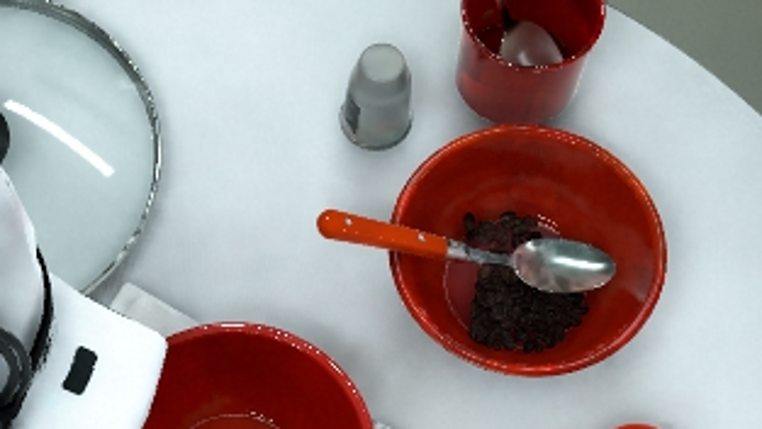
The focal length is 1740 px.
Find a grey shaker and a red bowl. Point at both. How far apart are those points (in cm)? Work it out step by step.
Grey shaker: pixel (381, 110), depth ~ 106.9 cm
Red bowl: pixel (305, 391), depth ~ 101.4 cm
Gap in the image plane ~ 17.8 cm
Depth gap = 106.9 - 101.4 = 5.5 cm
Distance = sqrt(gap in the image plane**2 + depth gap**2) = sqrt(17.8**2 + 5.5**2) = 18.6 cm
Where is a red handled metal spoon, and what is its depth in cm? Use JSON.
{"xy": [551, 274], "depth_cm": 105.5}
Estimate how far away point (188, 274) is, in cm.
108.4
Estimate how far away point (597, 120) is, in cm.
111.1
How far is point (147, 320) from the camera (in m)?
1.056
